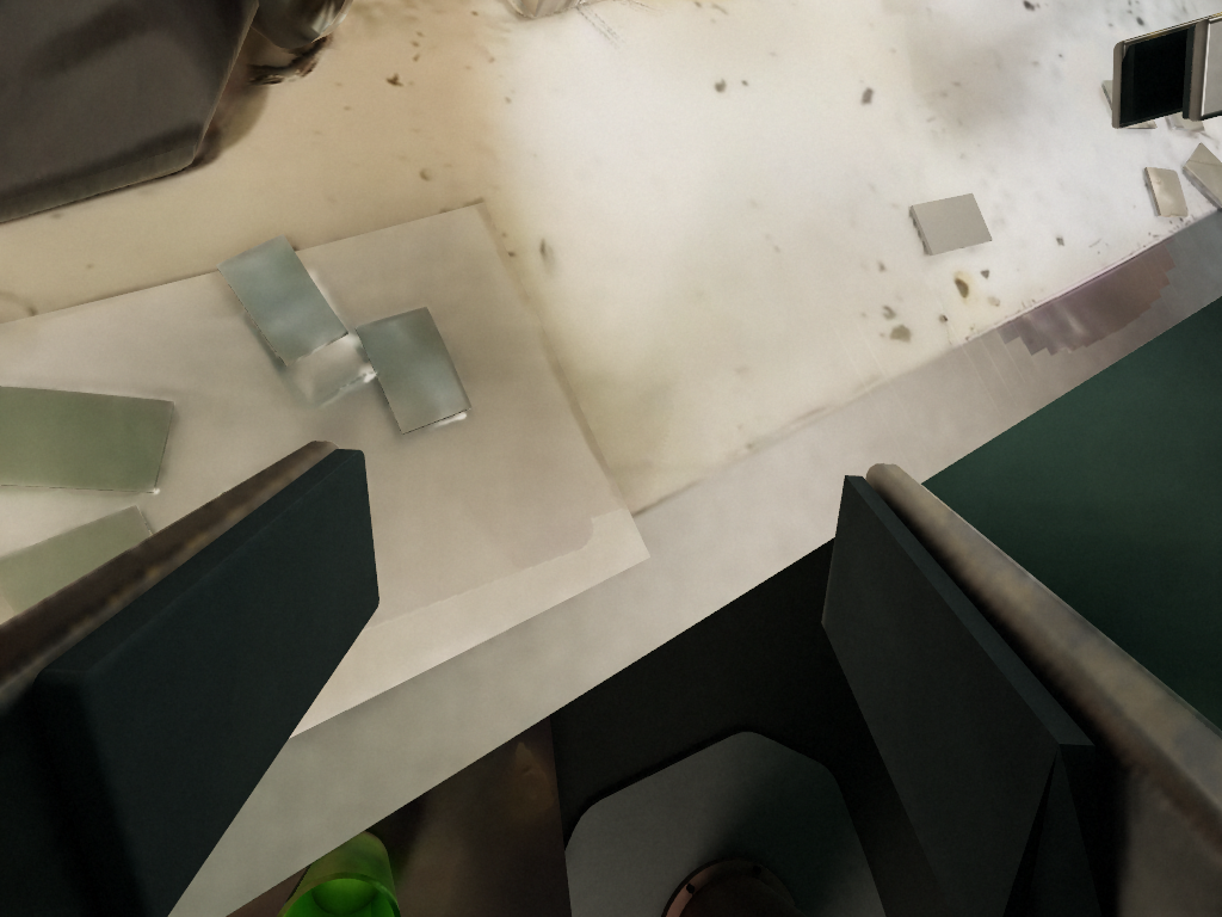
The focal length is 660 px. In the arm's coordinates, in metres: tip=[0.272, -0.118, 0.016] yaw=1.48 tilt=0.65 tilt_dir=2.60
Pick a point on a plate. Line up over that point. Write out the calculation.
Plate: pixel (266, 272)
Spot straight below the gripper: (490, 573)
Offset right in the image ~ -0.067 m
Offset up in the image ~ 0.075 m
Image right, in the arm's axes = (cos(yaw), sin(yaw)) = (cos(1.48), sin(1.48)) = (0.091, 0.996)
Image up, in the arm's axes = (-sin(yaw), cos(yaw)) = (-0.996, 0.091)
Move = offset right * image right + offset up * image up = -0.067 * (0.091, 0.996) + 0.075 * (-0.996, 0.091) = (-0.081, -0.060) m
Goal = tip + move = (0.272, -0.118) + (-0.081, -0.060) = (0.191, -0.178) m
Length of the move = sqrt((-0.081)**2 + (-0.060)**2) = 0.101 m
Lined up before moving (within 0.02 m)? 0.101 >= 0.02, so no
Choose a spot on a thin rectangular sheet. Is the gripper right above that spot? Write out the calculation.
Thin rectangular sheet: pixel (511, 473)
Spot straight below the gripper: (490, 573)
Offset right in the image ~ 0.003 m
Offset up in the image ~ 0.028 m
Image right, in the arm's axes = (cos(yaw), sin(yaw)) = (cos(1.48), sin(1.48)) = (0.091, 0.996)
Image up, in the arm's axes = (-sin(yaw), cos(yaw)) = (-0.996, 0.091)
Move = offset right * image right + offset up * image up = 0.003 * (0.091, 0.996) + 0.028 * (-0.996, 0.091) = (-0.028, 0.006) m
Goal = tip + move = (0.272, -0.118) + (-0.028, 0.006) = (0.244, -0.112) m
Length of the move = sqrt((-0.028)**2 + 0.006**2) = 0.029 m
Lined up (within 0.02 m)? 0.029 >= 0.02, so no
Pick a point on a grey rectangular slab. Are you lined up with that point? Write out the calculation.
Grey rectangular slab: pixel (957, 213)
Spot straight below the gripper: (490, 573)
Offset right in the image ~ 0.171 m
Offset up in the image ~ 0.151 m
Image right, in the arm's axes = (cos(yaw), sin(yaw)) = (cos(1.48), sin(1.48)) = (0.091, 0.996)
Image up, in the arm's axes = (-sin(yaw), cos(yaw)) = (-0.996, 0.091)
Move = offset right * image right + offset up * image up = 0.171 * (0.091, 0.996) + 0.151 * (-0.996, 0.091) = (-0.135, 0.184) m
Goal = tip + move = (0.272, -0.118) + (-0.135, 0.184) = (0.137, 0.066) m
Length of the move = sqrt((-0.135)**2 + 0.184**2) = 0.228 m
Lined up (within 0.02 m)? 0.228 >= 0.02, so no
